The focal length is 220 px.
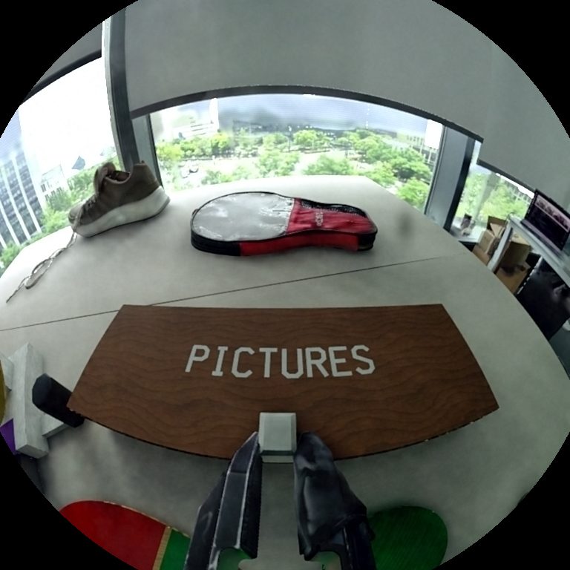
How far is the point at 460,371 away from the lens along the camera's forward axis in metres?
0.103

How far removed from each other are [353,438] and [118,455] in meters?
0.164

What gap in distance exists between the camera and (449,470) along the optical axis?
86mm

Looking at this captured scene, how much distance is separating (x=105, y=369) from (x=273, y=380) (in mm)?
113

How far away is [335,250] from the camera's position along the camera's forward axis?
0.273 meters

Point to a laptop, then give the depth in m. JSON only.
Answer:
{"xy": [526, 223], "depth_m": 0.617}

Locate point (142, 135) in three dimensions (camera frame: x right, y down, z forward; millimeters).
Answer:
(-507, -531, 540)

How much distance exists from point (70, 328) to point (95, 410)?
0.173 meters

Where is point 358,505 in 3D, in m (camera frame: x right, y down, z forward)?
(0.021, 0.061, 0.037)

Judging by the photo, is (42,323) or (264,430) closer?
(264,430)

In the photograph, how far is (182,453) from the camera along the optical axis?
10.7 cm

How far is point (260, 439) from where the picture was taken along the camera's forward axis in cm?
6.8

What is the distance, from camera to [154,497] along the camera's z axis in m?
0.078

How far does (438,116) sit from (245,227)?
2.852ft

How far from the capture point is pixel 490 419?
0.342 feet

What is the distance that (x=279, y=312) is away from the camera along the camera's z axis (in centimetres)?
15.3

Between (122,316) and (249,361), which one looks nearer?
(249,361)

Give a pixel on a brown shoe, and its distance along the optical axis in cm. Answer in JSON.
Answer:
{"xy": [93, 214], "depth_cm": 31.6}

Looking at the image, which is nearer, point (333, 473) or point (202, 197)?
point (333, 473)
